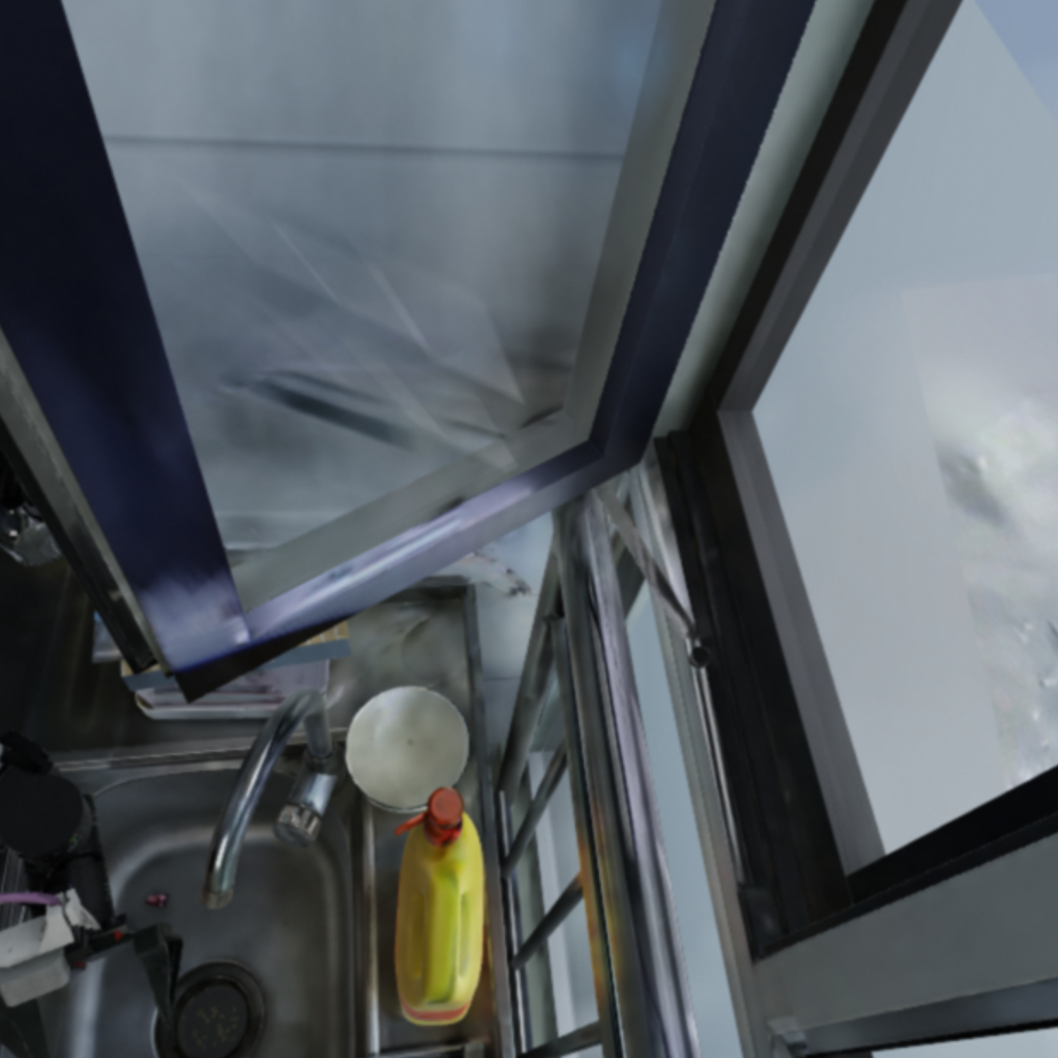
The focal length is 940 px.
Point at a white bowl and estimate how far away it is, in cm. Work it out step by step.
Position in the image: (415, 760)
Opposite edges: (356, 785), (456, 708)
Apparent size = sqrt((456 - 356)^2 + (785 - 708)^2) = 126 px
Real size: about 12.2 cm
Depth = focal length * real size / apparent size = 940 * 12.2 / 126 = 91.0 cm
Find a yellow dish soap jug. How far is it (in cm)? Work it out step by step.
Position in the image: (439, 877)
Opposite edges: (397, 919), (482, 919)
Apparent size = 482 - 397 = 85 px
Real size: about 6.8 cm
Depth = focal length * real size / apparent size = 940 * 6.8 / 85 = 75.2 cm
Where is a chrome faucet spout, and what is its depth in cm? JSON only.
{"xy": [214, 896], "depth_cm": 69.1}
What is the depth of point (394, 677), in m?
1.035
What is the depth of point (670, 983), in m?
0.604
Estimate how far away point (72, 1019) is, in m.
0.957
